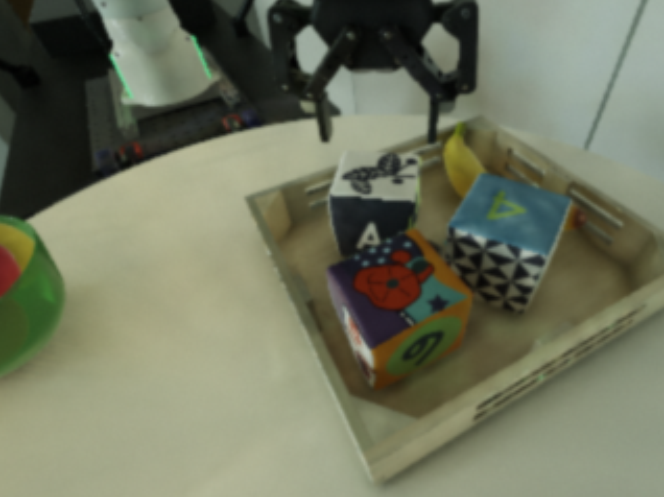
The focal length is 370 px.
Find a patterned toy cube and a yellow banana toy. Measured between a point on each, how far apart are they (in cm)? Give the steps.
Patterned toy cube: at (481, 232), depth ≈ 28.6 cm
Yellow banana toy: at (466, 176), depth ≈ 40.6 cm
Offset across the image ≈ 7.0 cm
Depth offset = 40.6 − 28.6 = 12.0 cm
Total distance = √(offset across the image² + depth offset²) = √(7.0² + 12.0²) = 13.9 cm
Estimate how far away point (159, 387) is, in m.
0.31
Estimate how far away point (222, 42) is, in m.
1.08
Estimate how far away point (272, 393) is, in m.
0.30
